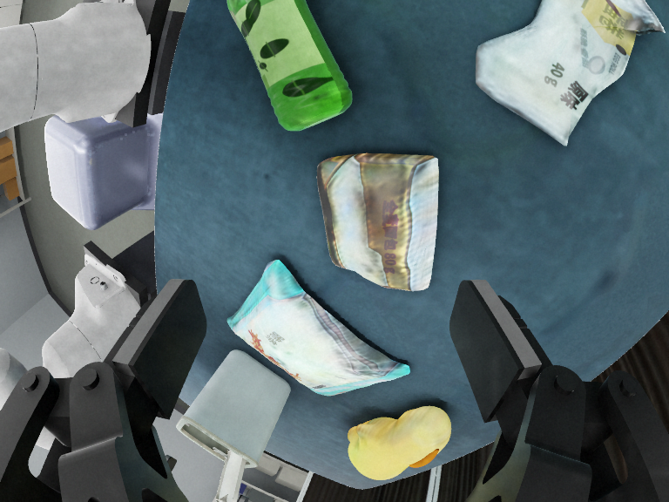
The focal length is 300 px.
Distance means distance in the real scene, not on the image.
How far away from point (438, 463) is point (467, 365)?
66.2 cm

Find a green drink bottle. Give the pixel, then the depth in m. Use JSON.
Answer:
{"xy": [272, 41], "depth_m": 0.179}

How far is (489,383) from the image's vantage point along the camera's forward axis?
0.062 metres

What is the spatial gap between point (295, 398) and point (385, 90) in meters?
0.530

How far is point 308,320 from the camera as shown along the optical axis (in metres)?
0.355

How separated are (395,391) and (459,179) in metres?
0.333

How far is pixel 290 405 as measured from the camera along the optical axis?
54.9 centimetres

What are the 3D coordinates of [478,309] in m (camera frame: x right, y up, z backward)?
(0.038, -0.016, -0.072)

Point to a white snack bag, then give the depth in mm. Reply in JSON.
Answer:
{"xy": [582, 64], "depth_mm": 145}

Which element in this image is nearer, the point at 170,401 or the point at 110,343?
the point at 170,401

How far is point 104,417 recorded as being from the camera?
3.7 cm

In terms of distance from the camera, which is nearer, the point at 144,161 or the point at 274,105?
the point at 274,105

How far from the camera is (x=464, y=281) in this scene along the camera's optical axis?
8.1 cm

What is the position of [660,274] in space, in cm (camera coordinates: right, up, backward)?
(38.9, -2.7, -20.1)

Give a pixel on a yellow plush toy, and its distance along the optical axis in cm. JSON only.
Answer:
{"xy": [425, 430], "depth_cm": 35.4}

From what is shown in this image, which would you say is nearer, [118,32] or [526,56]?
[526,56]

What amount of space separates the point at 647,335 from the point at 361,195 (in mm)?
875

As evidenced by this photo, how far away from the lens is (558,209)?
8.89 inches

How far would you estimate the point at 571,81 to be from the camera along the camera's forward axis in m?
0.157

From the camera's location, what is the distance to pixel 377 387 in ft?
1.409

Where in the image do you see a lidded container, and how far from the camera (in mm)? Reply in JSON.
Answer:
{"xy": [239, 384], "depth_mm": 438}
